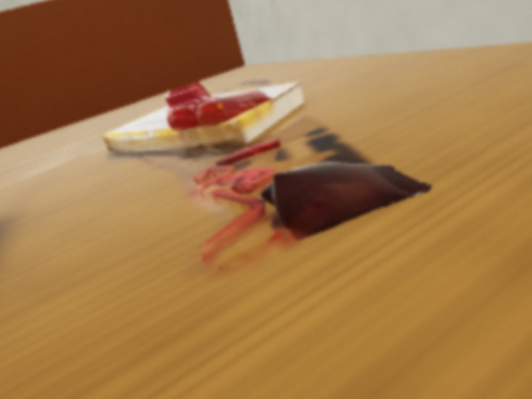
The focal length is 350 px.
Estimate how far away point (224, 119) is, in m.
0.593
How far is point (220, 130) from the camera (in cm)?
59.0
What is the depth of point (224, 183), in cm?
44.4
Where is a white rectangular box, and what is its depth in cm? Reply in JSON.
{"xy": [264, 115], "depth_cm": 63.3}
